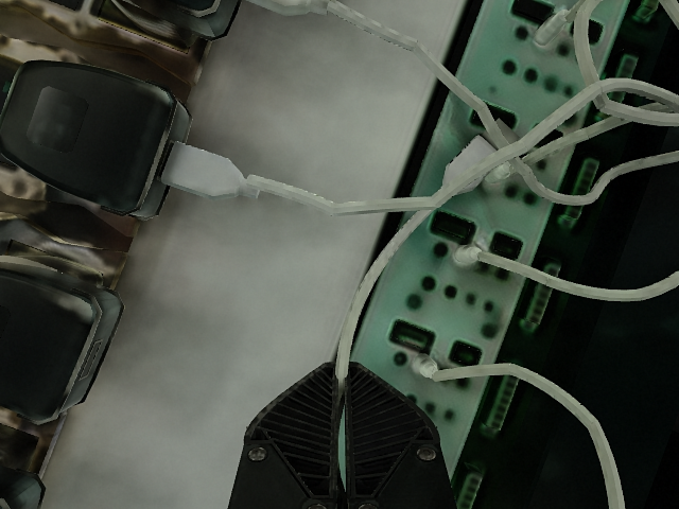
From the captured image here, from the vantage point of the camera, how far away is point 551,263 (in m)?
0.238

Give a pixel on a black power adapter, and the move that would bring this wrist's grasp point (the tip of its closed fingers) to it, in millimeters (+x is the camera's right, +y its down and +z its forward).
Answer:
(94, 148), offset (-77, -80, -15)

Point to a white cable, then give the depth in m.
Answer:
(614, 491), 0.151 m

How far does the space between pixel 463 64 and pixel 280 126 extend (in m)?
0.084

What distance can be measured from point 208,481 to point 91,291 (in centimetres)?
9.8

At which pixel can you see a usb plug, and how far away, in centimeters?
[206,168], 17.5 centimeters

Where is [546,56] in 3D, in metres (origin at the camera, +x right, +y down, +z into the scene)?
(0.090, -0.086, 0.231)

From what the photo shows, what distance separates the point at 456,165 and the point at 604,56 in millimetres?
86

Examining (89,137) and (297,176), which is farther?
(297,176)

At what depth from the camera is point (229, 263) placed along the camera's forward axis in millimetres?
222

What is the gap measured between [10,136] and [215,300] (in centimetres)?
9.5

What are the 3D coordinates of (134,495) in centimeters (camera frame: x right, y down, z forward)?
(-8.5, 10.0, 22.1)

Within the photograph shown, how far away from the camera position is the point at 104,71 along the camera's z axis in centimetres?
16.6

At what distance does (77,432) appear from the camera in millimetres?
220

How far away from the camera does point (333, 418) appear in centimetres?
14.7

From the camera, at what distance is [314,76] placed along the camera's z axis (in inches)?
8.81

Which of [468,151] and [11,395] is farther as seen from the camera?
[468,151]

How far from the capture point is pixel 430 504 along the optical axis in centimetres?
11.8

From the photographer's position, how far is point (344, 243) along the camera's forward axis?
0.734 ft

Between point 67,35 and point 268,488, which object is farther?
point 67,35
